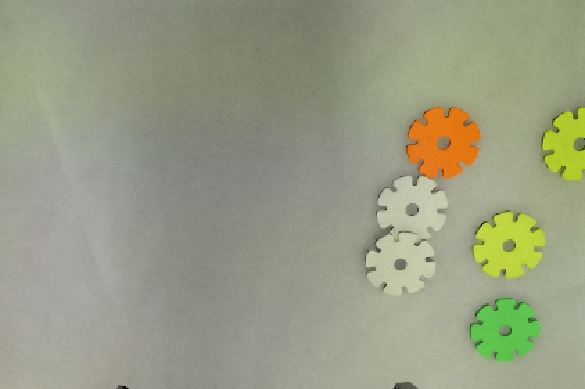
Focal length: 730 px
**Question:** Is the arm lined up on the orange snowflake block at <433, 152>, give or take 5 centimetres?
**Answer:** no

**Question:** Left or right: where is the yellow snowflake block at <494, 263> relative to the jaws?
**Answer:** right

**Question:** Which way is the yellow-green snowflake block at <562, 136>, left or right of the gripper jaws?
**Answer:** right

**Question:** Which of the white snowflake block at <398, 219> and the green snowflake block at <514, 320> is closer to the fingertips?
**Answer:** the white snowflake block

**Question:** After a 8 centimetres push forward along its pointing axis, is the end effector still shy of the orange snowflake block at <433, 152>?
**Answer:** yes

